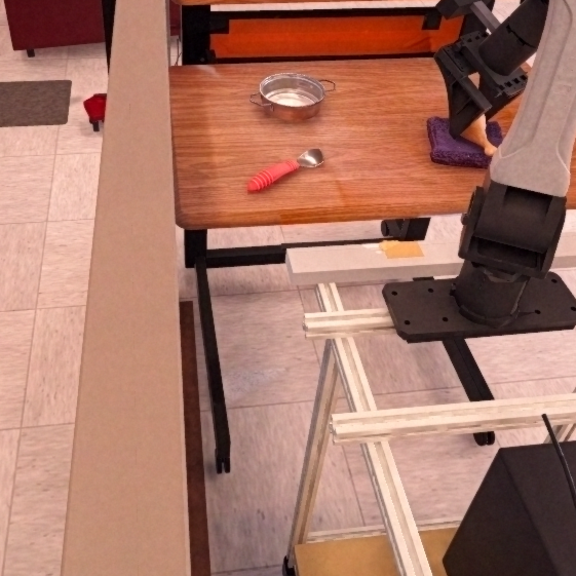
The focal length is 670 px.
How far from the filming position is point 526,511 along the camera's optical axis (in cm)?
79.0

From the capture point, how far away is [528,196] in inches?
24.77

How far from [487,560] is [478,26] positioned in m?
0.891

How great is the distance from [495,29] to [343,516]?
2.780ft

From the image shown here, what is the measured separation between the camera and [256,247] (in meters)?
1.564

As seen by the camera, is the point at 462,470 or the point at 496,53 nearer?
the point at 496,53

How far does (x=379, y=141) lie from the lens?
3.121ft

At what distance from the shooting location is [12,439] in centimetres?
126.8

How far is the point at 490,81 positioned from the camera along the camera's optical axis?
2.813ft

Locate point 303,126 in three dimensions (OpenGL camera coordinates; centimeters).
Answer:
(2.2, 23.8, -96.1)

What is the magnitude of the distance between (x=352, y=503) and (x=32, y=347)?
725 mm

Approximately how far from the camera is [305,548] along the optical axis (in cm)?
103.8

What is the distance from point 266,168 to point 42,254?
93.2 centimetres

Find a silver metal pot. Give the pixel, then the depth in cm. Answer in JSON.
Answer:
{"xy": [290, 93], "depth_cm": 102.3}

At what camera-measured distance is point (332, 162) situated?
904mm

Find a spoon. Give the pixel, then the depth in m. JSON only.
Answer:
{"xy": [306, 161], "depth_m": 0.897}

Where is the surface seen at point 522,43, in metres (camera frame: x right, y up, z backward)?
(0.292, 0.307, -0.827)

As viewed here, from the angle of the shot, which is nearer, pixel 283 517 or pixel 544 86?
pixel 544 86

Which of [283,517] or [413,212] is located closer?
[413,212]
